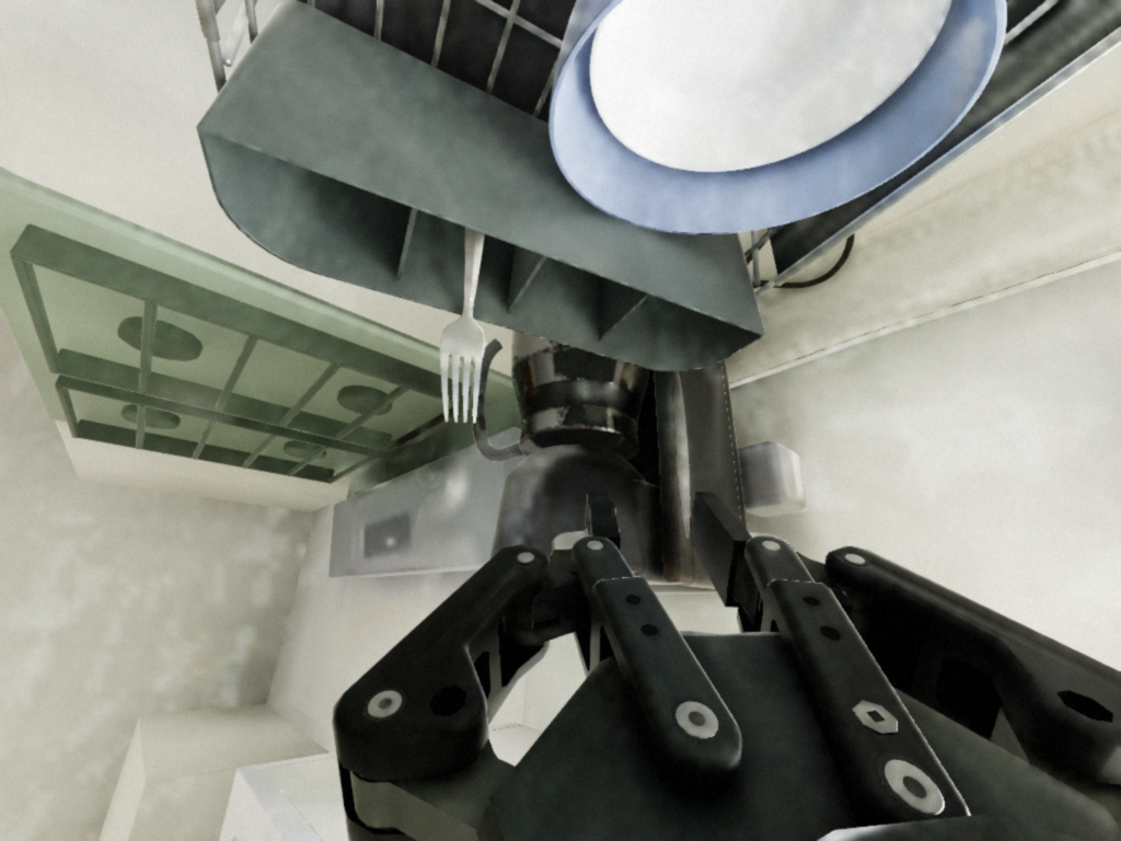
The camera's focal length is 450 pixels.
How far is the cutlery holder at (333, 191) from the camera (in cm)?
24.7
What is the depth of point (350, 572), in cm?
102.1
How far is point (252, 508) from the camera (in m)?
1.647
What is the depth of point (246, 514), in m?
1.631
